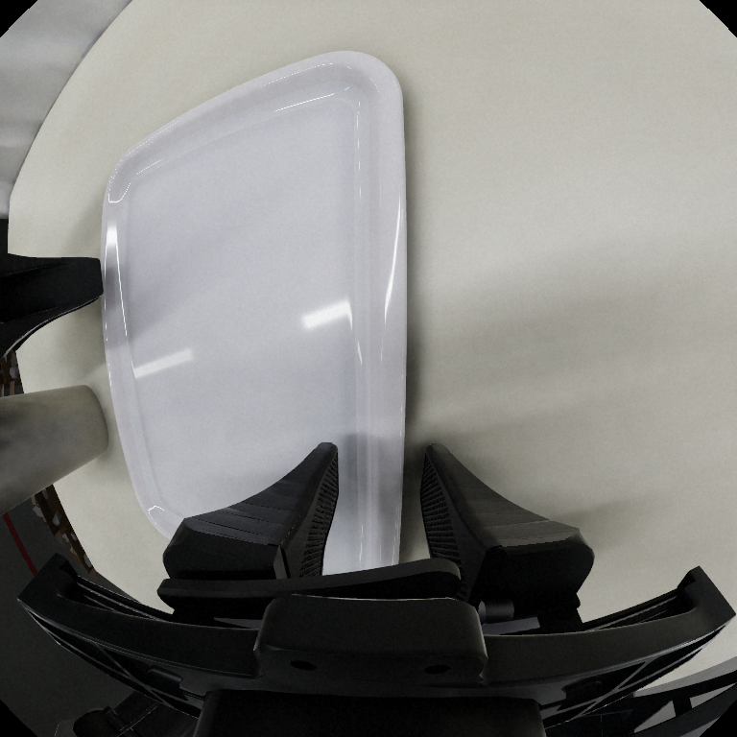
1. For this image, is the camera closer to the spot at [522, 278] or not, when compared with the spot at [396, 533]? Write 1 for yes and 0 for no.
1
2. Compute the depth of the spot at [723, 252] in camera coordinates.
2.6 in.
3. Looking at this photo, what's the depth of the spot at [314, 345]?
5.0 in.
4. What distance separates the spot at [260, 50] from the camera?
4.4 in.
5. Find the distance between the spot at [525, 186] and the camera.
3.6 in.
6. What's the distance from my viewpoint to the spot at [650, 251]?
3.1 in.
